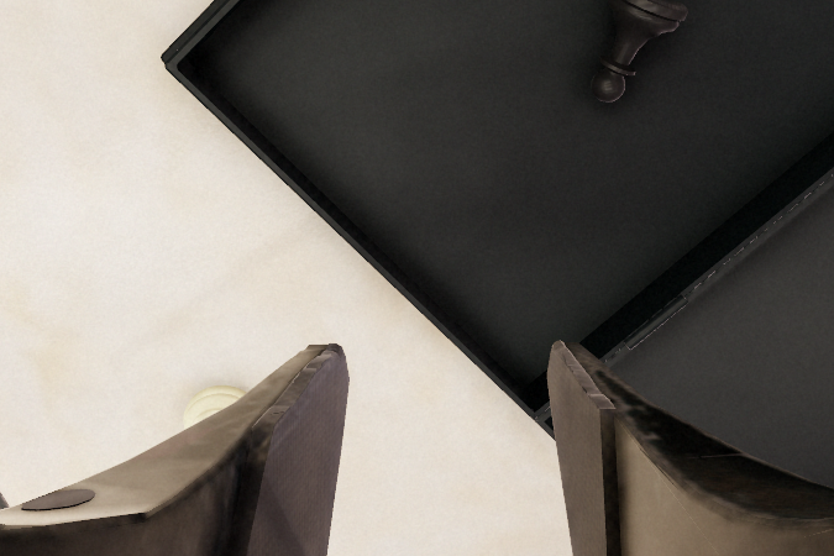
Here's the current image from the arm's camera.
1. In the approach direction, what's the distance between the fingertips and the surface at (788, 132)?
10.4 centimeters
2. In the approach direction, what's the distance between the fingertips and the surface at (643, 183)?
9.1 centimeters
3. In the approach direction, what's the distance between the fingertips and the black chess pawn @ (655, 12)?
9.5 centimeters
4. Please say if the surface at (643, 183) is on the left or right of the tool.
right
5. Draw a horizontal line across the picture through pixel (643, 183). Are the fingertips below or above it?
below
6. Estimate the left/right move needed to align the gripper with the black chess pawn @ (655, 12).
right: 5.6 centimeters
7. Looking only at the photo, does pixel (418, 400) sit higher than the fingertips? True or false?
false
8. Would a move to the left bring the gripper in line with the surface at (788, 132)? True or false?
false
